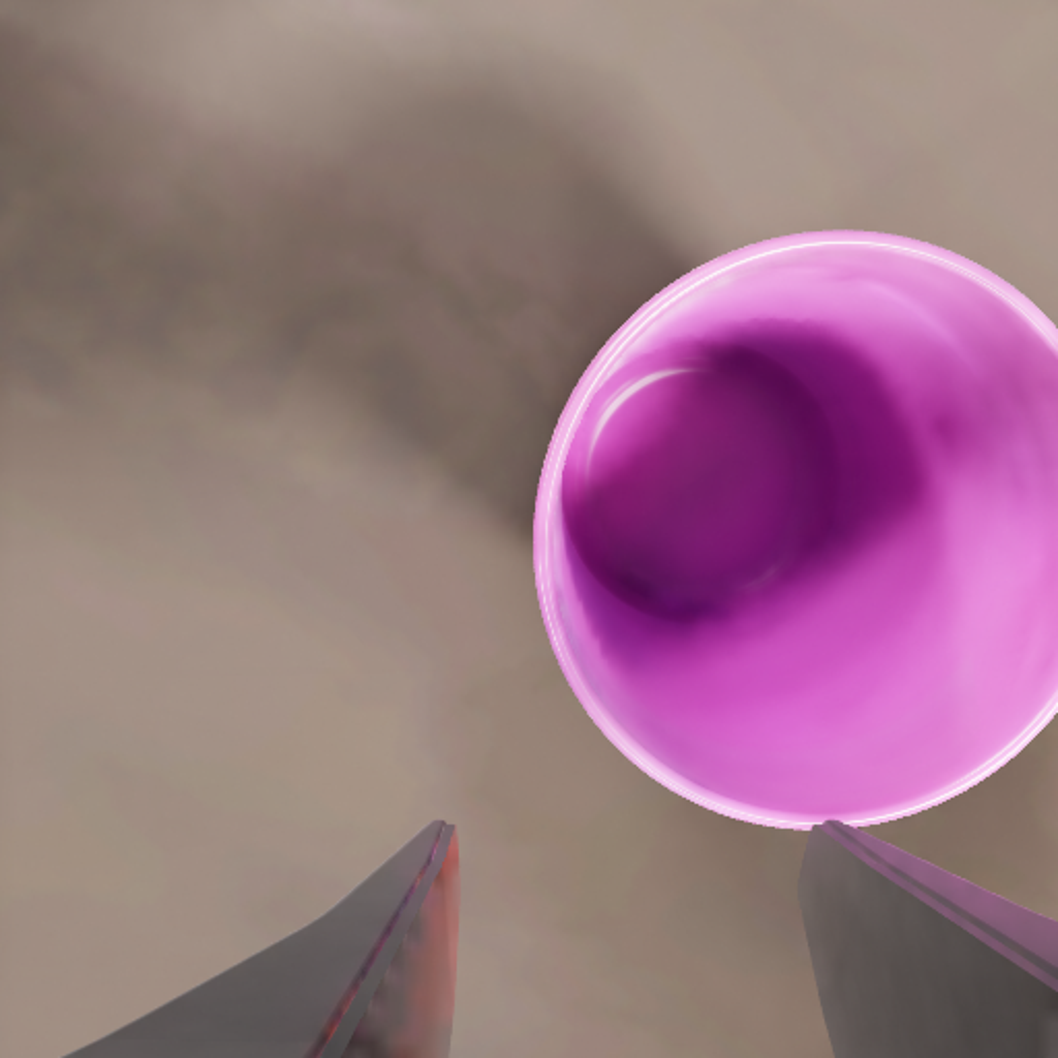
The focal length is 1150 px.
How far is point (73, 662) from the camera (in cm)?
22.1
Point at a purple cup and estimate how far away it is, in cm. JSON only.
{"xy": [778, 635], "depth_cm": 20.9}
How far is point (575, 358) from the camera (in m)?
0.221
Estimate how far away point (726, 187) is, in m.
0.219
